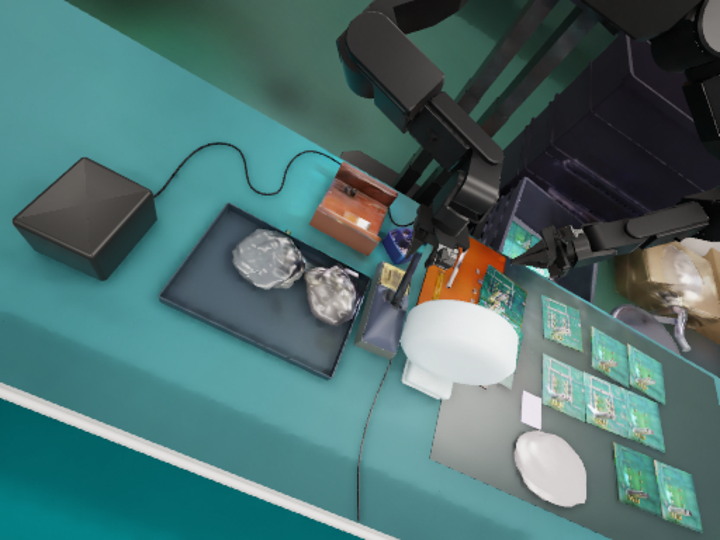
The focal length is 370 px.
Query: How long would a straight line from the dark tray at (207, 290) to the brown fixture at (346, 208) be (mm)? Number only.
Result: 352
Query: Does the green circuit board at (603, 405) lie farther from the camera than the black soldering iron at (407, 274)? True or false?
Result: true
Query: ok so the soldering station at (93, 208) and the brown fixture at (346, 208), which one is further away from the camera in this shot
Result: brown fixture
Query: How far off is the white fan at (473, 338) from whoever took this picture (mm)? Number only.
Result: 578
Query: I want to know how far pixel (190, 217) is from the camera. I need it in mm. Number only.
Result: 715
